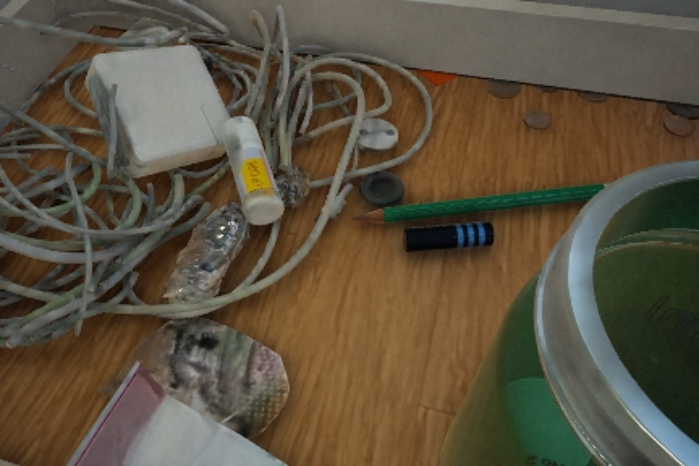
Before I do anything, I need to know how wide the small lip balm tube located at 245,151 is. Use mm.
22

What distance separates the dark grey disc located at 385,190 from the camera in mm?
347

What distance separates the dark grey disc located at 385,190 from the black striped cylinder located at 427,240 in mm?
51

